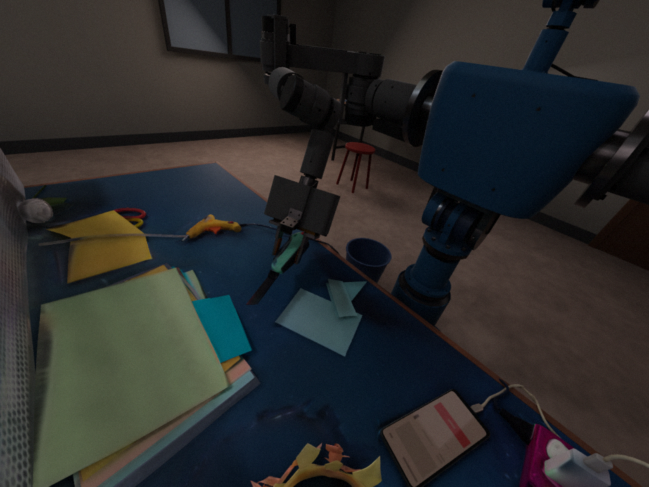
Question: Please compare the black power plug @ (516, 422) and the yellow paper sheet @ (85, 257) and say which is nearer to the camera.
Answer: the black power plug

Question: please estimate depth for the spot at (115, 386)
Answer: 37.2 cm

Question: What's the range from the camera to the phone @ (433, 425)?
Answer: 39.2 cm

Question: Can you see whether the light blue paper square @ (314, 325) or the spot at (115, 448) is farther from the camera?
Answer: the light blue paper square @ (314, 325)

